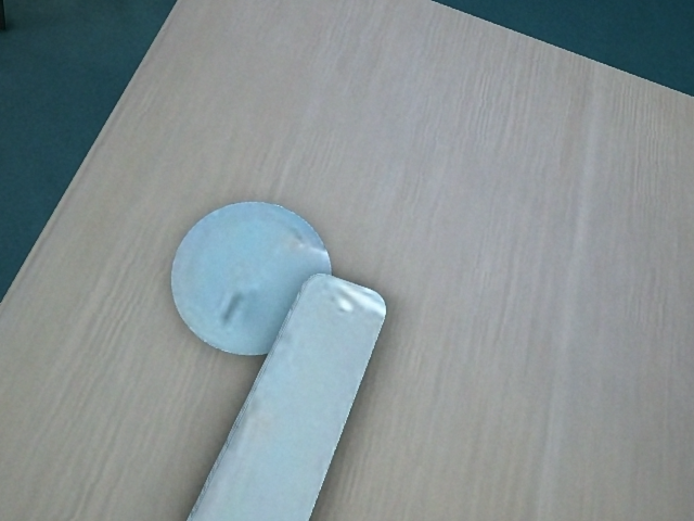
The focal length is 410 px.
distance from camera to the surface at (254,447): 14.0 centimetres
distance from camera to the surface at (683,220): 22.6 centimetres
distance from camera to the surface at (188,231): 17.5 centimetres
distance from camera to the surface at (306,170): 19.2 centimetres
distance from camera to the surface at (23,457): 14.3 centimetres
